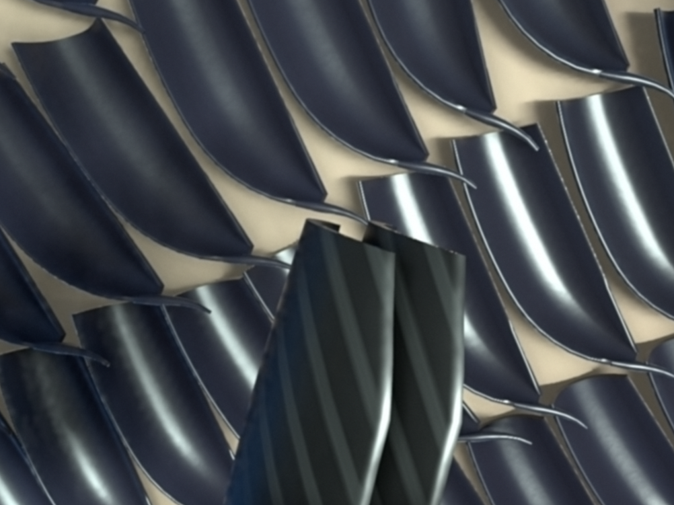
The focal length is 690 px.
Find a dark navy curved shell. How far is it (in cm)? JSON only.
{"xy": [561, 297], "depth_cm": 25.7}
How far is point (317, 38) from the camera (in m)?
0.240
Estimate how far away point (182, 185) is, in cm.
24.9
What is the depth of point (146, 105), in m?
0.240
